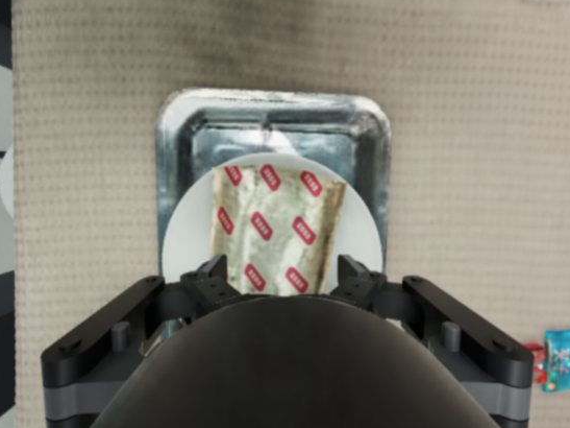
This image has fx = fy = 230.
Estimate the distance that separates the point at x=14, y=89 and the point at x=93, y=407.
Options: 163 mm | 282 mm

282 mm

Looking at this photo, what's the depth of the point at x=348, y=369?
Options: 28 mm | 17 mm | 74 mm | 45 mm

28 mm

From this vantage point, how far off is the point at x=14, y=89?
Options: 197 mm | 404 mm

197 mm

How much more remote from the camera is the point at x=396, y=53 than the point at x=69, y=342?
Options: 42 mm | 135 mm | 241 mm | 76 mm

135 mm

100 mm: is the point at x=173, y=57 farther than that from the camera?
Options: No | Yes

Yes

